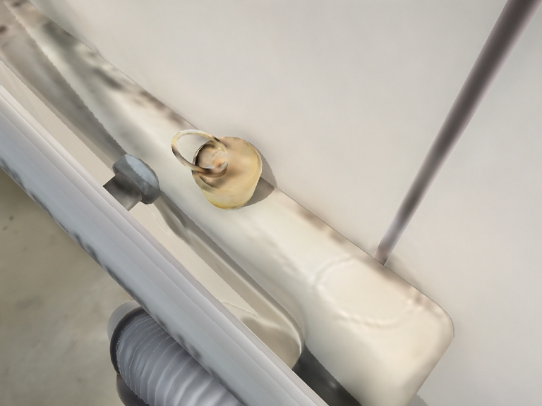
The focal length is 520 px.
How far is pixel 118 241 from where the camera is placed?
0.448 feet

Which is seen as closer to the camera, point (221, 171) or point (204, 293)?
point (204, 293)

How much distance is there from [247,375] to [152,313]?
0.098ft

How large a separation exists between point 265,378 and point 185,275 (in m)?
0.034

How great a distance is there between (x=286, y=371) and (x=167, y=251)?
1.78 inches

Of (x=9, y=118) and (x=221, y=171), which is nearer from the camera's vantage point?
(x=9, y=118)

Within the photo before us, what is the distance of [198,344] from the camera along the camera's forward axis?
13.5cm

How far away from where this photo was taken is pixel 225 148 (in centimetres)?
16.8

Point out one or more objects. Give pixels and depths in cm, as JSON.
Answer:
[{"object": "long grey pipe", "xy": [155, 276], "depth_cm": 13.6}]

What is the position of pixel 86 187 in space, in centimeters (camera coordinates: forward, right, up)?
(13.9, -4.9, 0.4)

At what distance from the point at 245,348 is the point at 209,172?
55 mm

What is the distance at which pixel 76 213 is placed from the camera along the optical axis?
0.136 metres

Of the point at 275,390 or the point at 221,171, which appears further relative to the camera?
the point at 221,171

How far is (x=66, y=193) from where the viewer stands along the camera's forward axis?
0.448 ft

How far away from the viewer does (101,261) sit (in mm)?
138

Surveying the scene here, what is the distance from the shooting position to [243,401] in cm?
13.5

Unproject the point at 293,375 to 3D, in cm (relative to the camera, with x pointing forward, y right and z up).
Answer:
(13.9, 0.6, -4.6)

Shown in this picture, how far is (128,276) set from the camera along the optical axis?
136 mm
